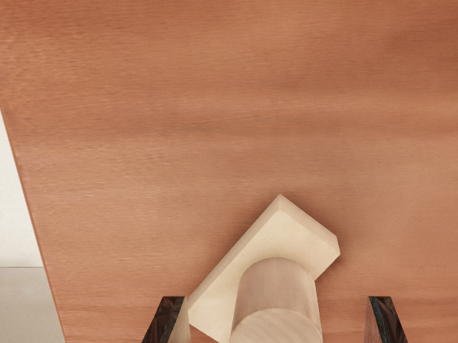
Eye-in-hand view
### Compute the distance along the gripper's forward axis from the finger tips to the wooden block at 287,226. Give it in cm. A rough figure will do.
around 1 cm

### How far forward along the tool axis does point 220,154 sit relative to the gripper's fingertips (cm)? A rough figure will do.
around 3 cm

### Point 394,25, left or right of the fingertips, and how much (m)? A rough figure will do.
right: 0.04 m

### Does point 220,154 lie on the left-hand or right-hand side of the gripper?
left

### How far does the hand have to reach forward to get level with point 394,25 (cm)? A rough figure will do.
around 3 cm

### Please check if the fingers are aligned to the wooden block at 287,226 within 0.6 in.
no

